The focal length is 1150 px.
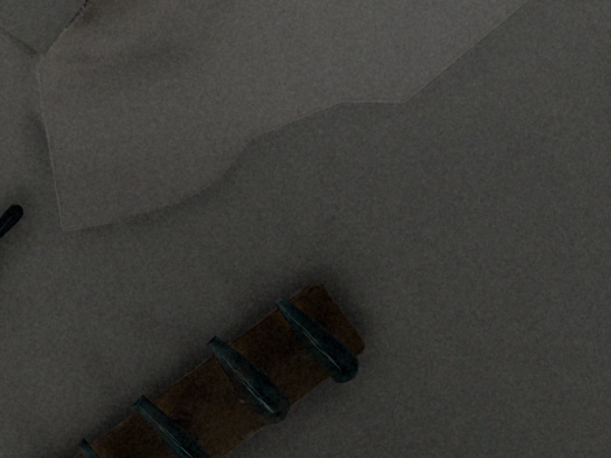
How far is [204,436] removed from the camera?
32.2 cm

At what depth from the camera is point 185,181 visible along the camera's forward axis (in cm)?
33.2

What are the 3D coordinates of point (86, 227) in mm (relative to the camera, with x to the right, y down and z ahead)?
(-63, 0, 327)

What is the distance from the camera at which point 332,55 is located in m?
0.34

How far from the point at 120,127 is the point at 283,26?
0.187 ft

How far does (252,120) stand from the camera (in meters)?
0.34

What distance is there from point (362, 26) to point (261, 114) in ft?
0.13

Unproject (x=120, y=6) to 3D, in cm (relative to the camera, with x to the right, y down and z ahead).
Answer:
(-5.4, -6.5, 33.1)

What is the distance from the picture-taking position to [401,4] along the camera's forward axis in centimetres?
34.5

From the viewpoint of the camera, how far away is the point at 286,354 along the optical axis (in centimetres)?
32.7

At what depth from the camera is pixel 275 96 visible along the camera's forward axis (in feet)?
1.11

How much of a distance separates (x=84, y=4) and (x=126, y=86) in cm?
2.8

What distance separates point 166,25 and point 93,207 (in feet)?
0.19

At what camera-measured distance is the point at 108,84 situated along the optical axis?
1.085 ft
